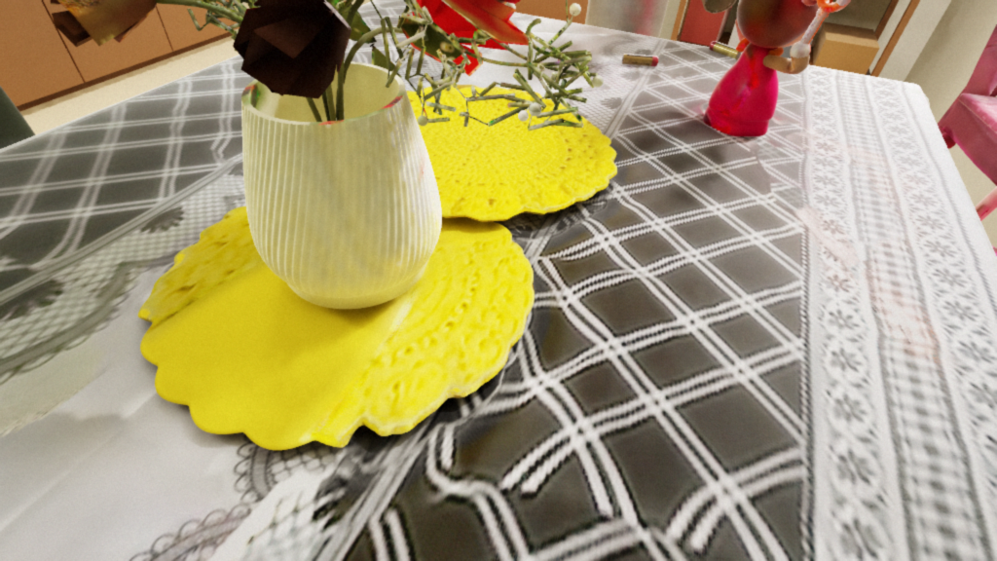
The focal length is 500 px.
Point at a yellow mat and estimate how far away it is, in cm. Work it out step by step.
Position in the image: (226, 375)
Endpoints: (152, 323), (517, 340)
Apparent size = √((517 − 152)² + (340 − 323)²) = 365 px
Physical size ≈ 23.9 cm
Distance = focal length × physical size / apparent size = 500 × 23.9 / 365 = 32.7 cm
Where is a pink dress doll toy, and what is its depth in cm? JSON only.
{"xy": [750, 93], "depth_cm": 54.7}
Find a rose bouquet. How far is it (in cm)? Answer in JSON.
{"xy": [292, 51], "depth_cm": 15.9}
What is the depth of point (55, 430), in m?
0.278
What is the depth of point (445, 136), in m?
0.523
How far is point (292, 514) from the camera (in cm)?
25.1
